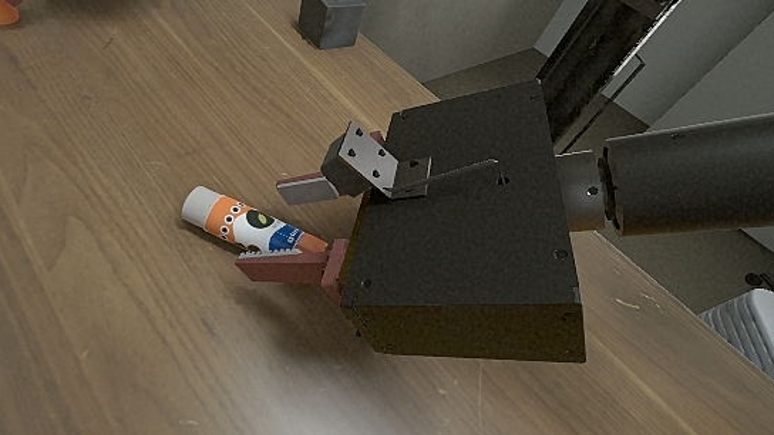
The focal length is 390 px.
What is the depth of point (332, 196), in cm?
26.0
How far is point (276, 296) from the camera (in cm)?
25.5
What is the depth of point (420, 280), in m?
0.15
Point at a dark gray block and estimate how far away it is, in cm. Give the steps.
Position in the image: (330, 23)
Opposite edges: (300, 11), (361, 20)
Size in the image = √((361 - 300)² + (20 - 11)²) = 62 px
Real size ≈ 7.2 cm
Depth = focal length · real size / size in the image = 390 · 7.2 / 62 = 45.3 cm
